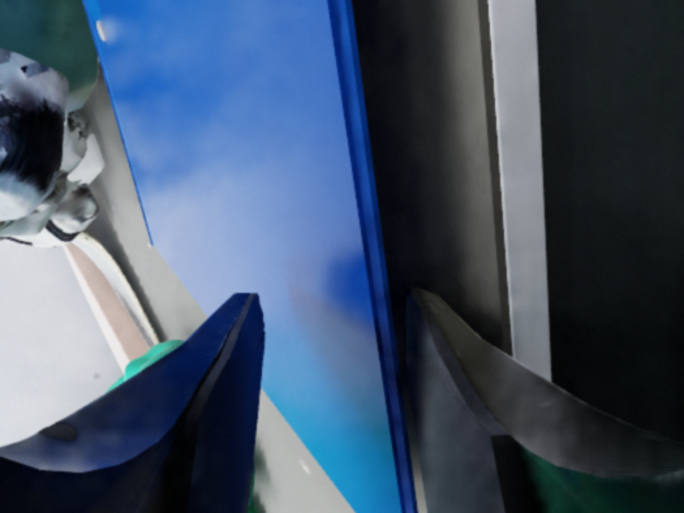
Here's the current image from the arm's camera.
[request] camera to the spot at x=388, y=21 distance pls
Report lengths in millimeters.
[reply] Its depth is about 120 mm.
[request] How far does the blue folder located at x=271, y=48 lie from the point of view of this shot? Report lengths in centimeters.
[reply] It's about 11.7 cm away.
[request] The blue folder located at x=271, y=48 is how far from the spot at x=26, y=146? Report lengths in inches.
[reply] Roughly 9.3 in in a straight line.
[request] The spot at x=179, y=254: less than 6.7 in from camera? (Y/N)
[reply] N
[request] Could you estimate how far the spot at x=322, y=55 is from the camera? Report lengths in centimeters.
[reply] 10.1 cm from the camera.
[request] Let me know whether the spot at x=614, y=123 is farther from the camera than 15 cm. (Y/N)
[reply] N
